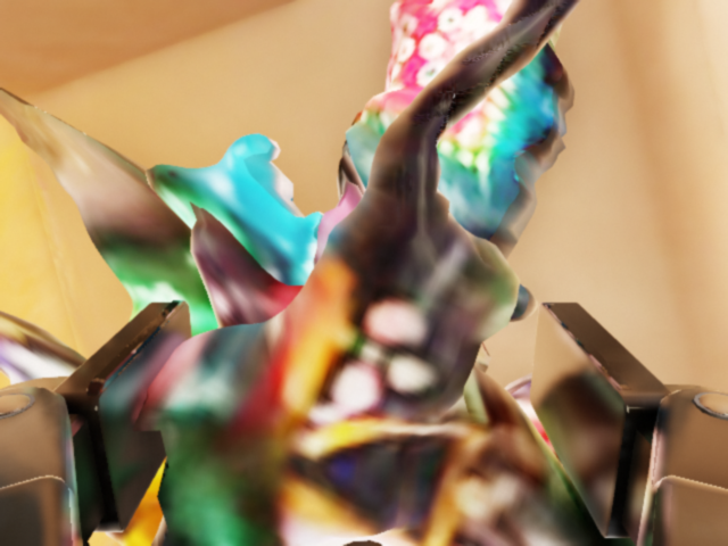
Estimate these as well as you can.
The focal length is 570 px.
In camera coordinates, the spot at pixel (625, 386) has a depth of 0.074 m.
In camera coordinates, the spot at pixel (669, 217) has a depth of 0.153 m.
In camera coordinates, the spot at pixel (168, 288) has a depth of 0.178 m.
In camera coordinates, the spot at pixel (597, 207) has a depth of 0.157 m.
In camera coordinates, the spot at pixel (493, 121) has a depth of 0.134 m.
In camera coordinates, the spot at pixel (106, 272) has a depth of 0.202 m.
